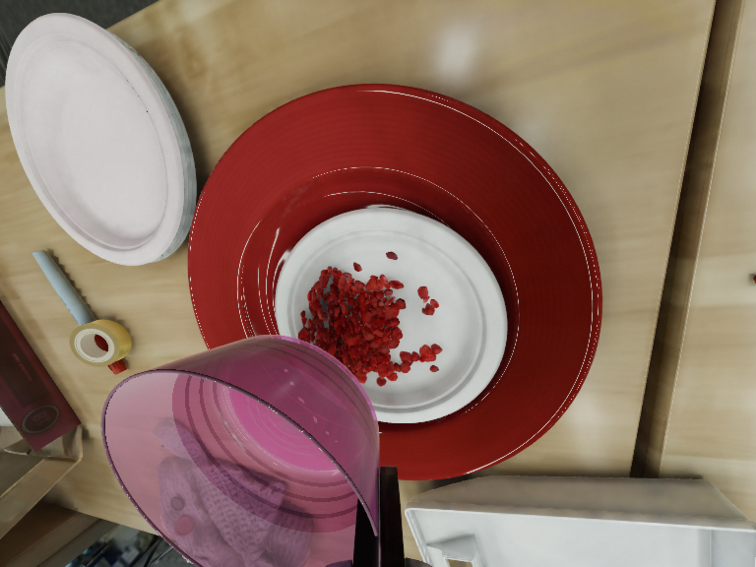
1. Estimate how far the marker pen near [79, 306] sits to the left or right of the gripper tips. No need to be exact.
From here, 31 cm left.
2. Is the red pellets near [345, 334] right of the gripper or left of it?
For the red pellets near [345, 334], it's left.
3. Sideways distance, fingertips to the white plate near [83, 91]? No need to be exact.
21 cm left, approximately.
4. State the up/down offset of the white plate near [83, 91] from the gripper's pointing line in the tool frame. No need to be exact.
18 cm up relative to the gripper axis.
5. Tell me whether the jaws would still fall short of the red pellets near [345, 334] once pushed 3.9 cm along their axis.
yes
